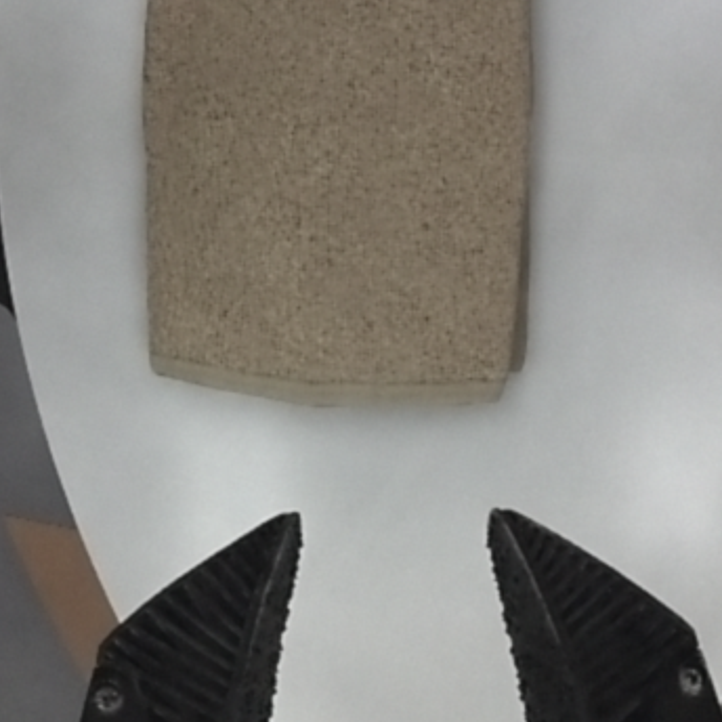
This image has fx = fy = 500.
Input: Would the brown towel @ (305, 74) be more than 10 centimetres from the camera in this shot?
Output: Yes.
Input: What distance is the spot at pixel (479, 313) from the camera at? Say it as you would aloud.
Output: Twenty-three centimetres.
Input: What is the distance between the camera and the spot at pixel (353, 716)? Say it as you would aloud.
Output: Thirty-eight centimetres.
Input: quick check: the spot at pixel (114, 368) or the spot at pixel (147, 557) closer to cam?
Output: The spot at pixel (114, 368).
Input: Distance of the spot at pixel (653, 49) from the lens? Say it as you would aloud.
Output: Twenty centimetres.
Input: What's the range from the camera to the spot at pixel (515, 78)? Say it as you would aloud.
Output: Nineteen centimetres.
